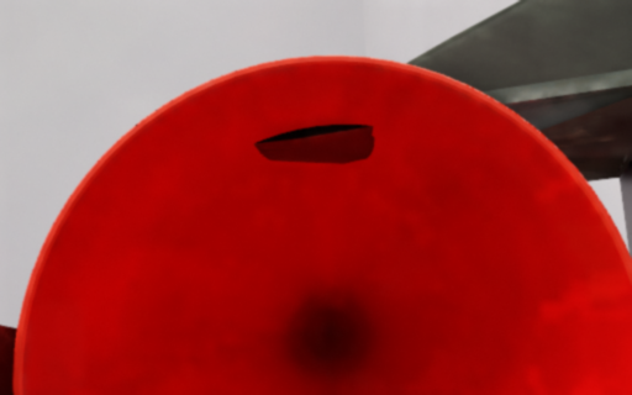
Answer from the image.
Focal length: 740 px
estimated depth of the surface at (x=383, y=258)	18.4 cm
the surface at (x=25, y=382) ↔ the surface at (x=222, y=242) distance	7.4 cm
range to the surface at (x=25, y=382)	9.7 cm
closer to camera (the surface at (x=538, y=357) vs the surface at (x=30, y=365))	The surface at (x=30, y=365)
